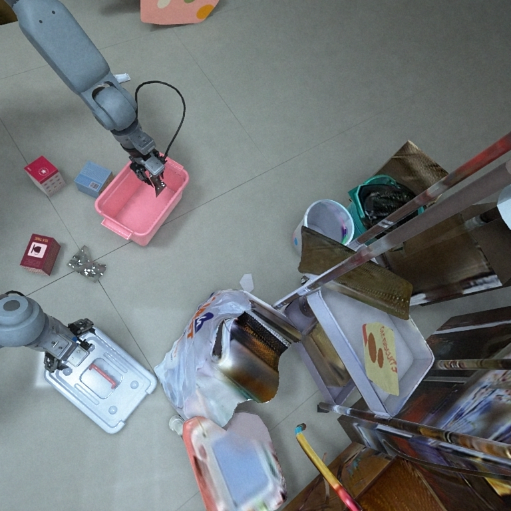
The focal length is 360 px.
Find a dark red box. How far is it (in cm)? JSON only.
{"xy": [40, 257], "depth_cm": 106.1}
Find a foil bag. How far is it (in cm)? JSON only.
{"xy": [93, 274], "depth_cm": 114.9}
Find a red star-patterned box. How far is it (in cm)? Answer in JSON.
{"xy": [48, 174], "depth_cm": 111.0}
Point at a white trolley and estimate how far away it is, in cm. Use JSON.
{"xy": [340, 346], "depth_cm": 83.5}
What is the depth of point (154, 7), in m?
1.414
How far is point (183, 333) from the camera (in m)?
1.147
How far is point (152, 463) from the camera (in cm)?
103.4
